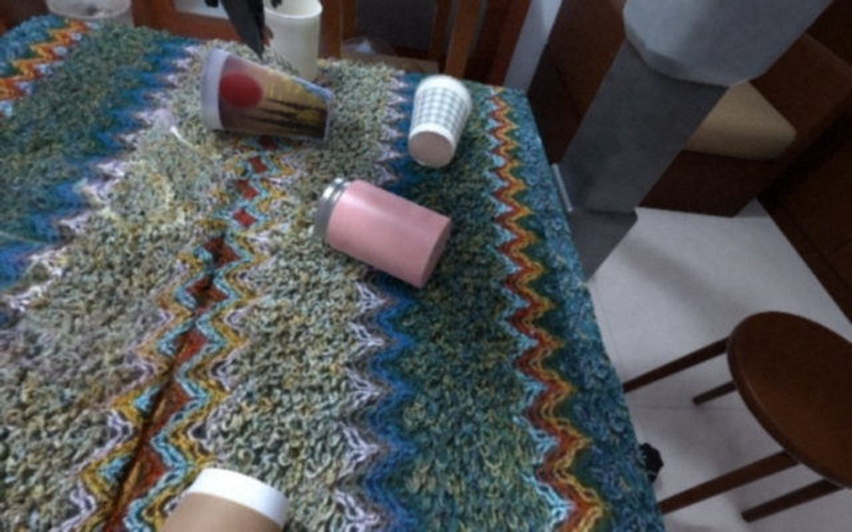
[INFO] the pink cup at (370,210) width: 64 millimetres.
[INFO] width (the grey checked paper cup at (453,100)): 59 millimetres.
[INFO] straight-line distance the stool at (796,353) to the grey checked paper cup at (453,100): 781 millimetres.
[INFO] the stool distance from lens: 742 millimetres.
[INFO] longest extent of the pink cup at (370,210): 120 millimetres.
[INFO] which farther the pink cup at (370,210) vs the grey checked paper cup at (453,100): The grey checked paper cup.
